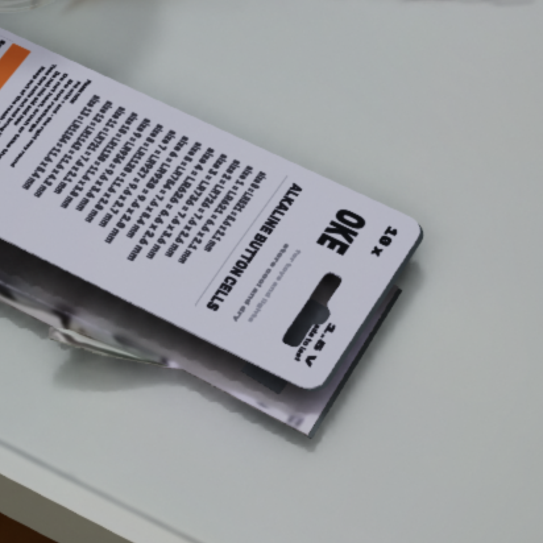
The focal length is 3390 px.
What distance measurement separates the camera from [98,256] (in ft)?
2.563

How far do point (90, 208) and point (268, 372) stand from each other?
2.29 inches

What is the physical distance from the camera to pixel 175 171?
0.798 meters

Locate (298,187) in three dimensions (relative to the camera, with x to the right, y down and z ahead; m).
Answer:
(0.006, -0.020, 0.798)

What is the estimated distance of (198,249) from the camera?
0.785m

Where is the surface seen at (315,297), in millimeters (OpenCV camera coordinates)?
(10, 6, 787)

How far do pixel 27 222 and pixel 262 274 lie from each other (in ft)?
0.184

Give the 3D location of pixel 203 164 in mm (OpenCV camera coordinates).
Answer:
(-16, -25, 800)

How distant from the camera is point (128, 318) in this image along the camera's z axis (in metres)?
0.780

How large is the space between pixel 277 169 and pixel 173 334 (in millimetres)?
50

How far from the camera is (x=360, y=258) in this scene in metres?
0.787

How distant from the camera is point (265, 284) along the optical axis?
78.0cm

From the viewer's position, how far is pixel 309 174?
800mm

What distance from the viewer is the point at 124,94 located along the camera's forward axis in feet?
2.659

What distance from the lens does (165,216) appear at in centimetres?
78.9

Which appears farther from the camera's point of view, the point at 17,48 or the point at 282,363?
the point at 17,48

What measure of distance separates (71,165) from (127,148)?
0.014 metres

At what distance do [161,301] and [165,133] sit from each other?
4.9cm

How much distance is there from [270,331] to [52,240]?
0.056 metres
